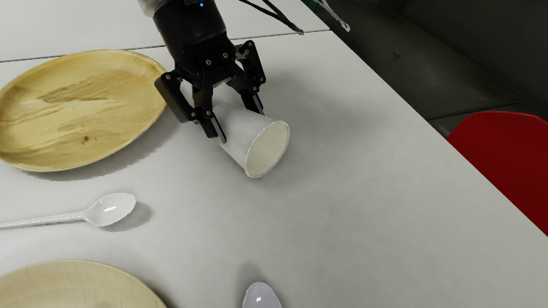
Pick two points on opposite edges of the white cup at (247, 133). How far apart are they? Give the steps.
Actual size: about 6.4 cm
Edges: (237, 162), (255, 112)
Apparent size = sqrt((255 - 237)^2 + (162 - 112)^2) = 53 px
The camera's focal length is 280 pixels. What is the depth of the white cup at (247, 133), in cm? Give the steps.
Distance from the camera = focal length * actual size / apparent size = 280 * 6.4 / 53 = 33.8 cm
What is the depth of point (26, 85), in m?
0.44
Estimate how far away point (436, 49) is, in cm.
139.4
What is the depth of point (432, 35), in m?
1.49
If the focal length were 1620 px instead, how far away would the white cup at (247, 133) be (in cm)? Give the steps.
Distance from the camera = focal length * actual size / apparent size = 1620 * 6.4 / 53 = 195.6 cm
